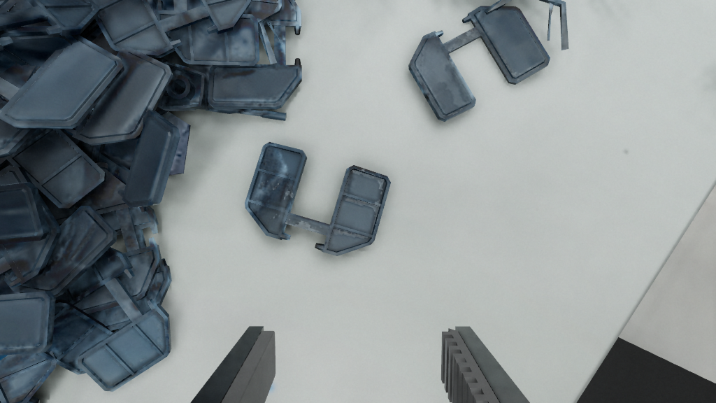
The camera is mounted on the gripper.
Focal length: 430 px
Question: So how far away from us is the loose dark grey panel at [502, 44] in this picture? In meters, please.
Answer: I'd say 0.217m.

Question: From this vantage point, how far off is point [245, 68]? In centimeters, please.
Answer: 20.6cm, roughly.

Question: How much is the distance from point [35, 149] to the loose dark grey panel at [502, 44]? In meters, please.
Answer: Approximately 0.218m.

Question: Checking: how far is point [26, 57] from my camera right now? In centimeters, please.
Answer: The depth is 16.3cm.

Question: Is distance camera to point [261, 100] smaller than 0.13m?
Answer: no

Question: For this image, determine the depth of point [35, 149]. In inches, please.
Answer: 7.1in or so.

